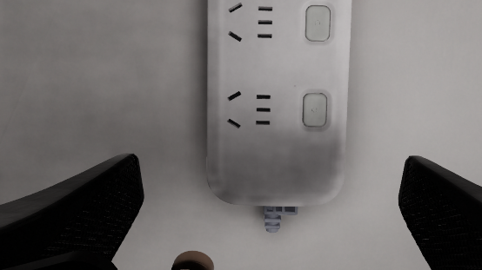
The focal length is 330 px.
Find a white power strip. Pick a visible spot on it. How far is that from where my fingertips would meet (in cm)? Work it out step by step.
Where the fingertips would meet: pixel (272, 175), depth ~ 12.5 cm
White power strip: pixel (292, 80), depth ~ 16.0 cm
Ahead = object depth - fingertip depth = 16.0 - 12.5 = 3.5 cm
Right of the fingertips ~ 0.9 cm
Down from the fingertips ~ -4.0 cm
Distance = sqrt(ahead**2 + right**2 + down**2) = sqrt(3.5**2 + 0.9**2 + (-4.0)**2) = 5.4 cm
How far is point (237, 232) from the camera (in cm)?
19.6
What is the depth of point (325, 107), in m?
0.162
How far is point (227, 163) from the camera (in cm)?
16.3
